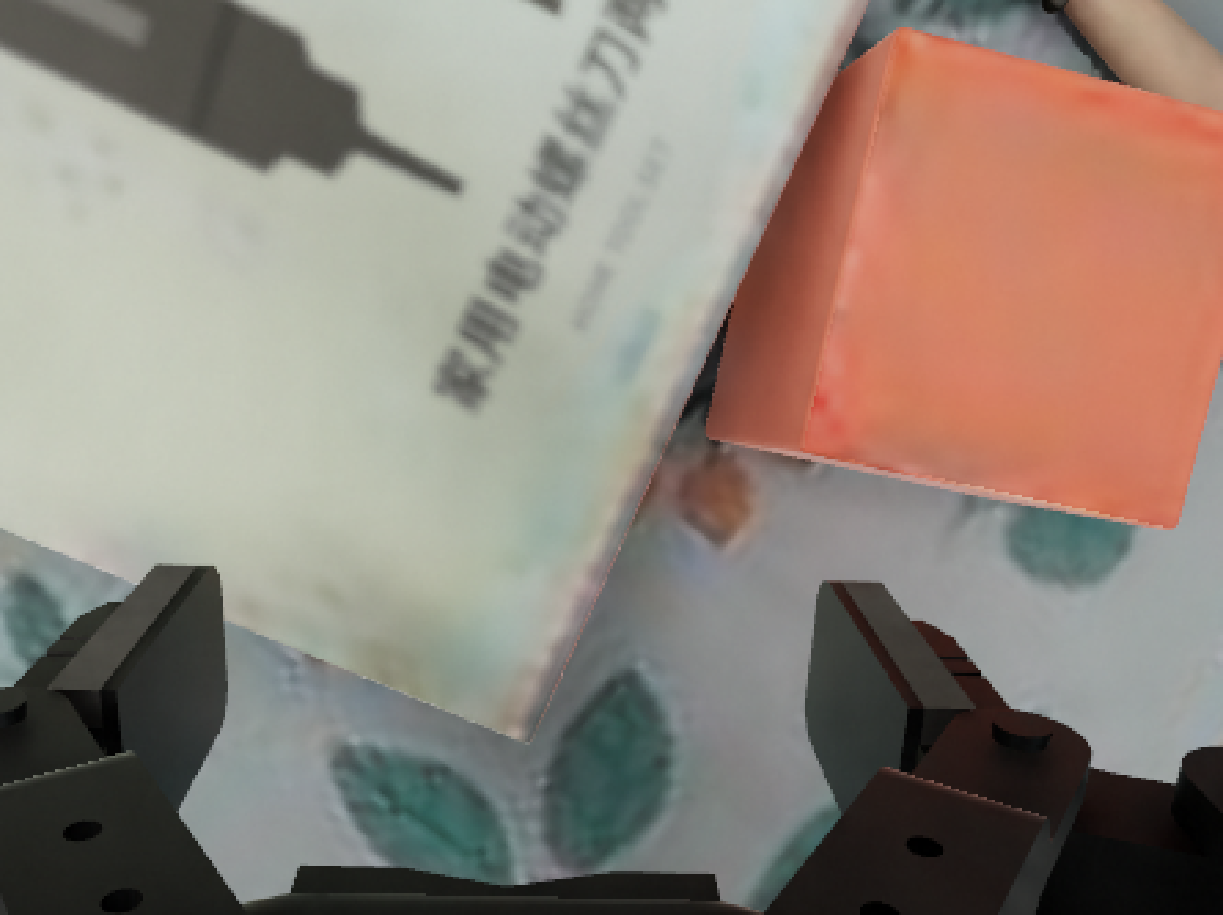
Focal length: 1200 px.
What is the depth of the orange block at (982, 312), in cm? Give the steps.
Real size ≈ 6.9 cm
Edges: (937, 486), (1047, 65)
Apparent size = √((1047 - 937)² + (486 - 65)²) = 435 px
Distance = focal length × real size / apparent size = 1200 × 6.9 / 435 = 19.0 cm
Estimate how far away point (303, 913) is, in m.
0.082
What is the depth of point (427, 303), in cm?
20.2
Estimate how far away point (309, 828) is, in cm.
26.3
